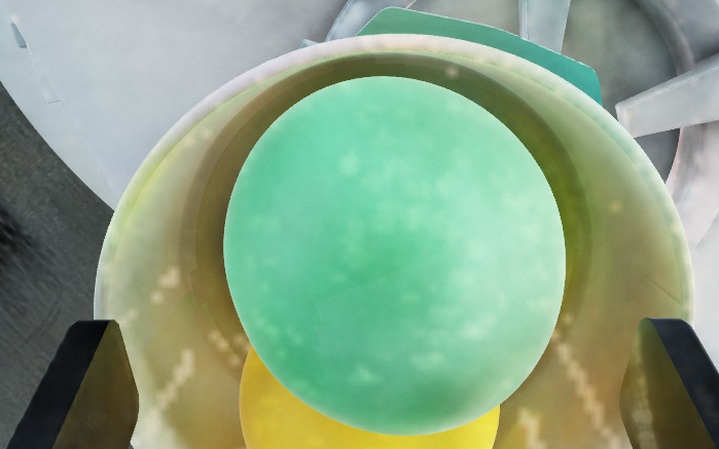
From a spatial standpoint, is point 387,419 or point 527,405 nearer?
point 387,419

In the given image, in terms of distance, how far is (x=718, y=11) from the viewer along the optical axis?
0.629 ft

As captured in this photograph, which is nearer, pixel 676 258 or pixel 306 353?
pixel 306 353

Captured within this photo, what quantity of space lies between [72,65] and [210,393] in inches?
4.24

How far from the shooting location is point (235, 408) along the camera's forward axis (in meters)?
0.188

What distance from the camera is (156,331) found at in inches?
6.56

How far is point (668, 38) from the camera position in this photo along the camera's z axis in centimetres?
20.3

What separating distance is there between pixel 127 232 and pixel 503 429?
0.117m

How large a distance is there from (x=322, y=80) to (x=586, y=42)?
0.084 m

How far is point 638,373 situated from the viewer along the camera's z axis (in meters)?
0.104

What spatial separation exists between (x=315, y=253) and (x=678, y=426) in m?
0.055

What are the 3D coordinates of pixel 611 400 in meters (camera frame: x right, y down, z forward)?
(0.061, 0.042, 0.162)

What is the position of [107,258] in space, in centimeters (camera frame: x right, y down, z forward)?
(-5.0, 0.7, 13.4)

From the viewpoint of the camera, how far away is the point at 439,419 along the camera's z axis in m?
0.106

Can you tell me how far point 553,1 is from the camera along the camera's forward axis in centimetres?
17.8

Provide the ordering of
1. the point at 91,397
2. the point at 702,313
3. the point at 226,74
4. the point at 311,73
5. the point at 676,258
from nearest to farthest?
the point at 91,397
the point at 676,258
the point at 311,73
the point at 226,74
the point at 702,313

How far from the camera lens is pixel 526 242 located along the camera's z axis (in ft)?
0.327
